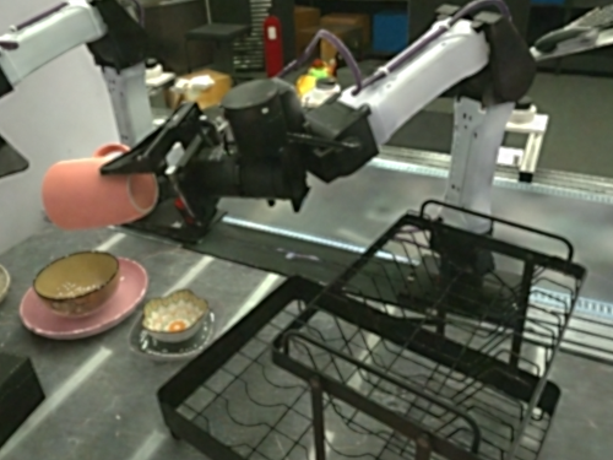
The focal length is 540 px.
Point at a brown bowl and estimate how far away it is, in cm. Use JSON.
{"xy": [85, 280], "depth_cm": 93.0}
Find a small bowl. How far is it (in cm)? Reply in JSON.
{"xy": [179, 323], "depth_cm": 83.9}
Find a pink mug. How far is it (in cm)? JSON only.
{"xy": [72, 207], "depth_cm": 58.7}
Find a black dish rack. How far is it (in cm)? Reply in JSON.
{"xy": [298, 287], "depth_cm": 84.4}
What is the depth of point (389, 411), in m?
0.396
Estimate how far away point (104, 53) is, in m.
0.897
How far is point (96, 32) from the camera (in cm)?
84.0
